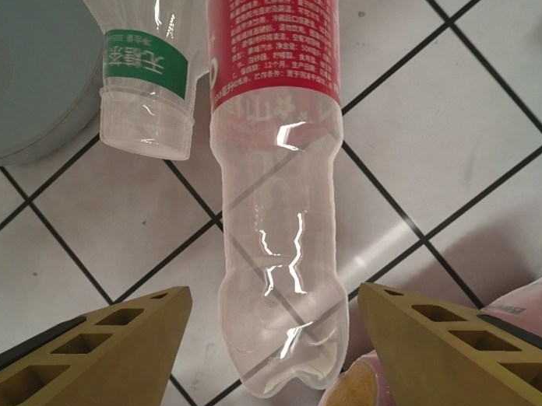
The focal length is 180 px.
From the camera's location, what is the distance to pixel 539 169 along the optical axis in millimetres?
120

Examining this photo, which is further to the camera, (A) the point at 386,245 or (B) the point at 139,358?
(A) the point at 386,245

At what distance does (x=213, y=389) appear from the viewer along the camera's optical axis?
0.118 meters

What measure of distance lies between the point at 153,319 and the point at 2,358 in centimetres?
3.1

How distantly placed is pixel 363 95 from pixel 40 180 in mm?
237

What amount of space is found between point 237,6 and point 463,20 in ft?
0.508

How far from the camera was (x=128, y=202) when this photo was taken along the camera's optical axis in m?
0.122

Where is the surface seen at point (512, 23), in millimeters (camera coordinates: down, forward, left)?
(-112, 123, -152)

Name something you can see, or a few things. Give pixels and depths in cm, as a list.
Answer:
- clear plastic bottle [299,146]: 6.4 cm

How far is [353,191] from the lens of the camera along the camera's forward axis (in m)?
0.121

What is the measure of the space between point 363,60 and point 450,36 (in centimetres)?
5.6

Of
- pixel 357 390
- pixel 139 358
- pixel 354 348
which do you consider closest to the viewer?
pixel 139 358

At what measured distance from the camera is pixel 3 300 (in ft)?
0.398

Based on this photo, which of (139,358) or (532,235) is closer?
(139,358)

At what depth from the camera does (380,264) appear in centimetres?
12.0

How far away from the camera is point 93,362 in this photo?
0.123 ft

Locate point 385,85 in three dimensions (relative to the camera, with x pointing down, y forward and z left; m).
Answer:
(-0.077, 0.123, -0.075)

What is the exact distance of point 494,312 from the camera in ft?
0.315
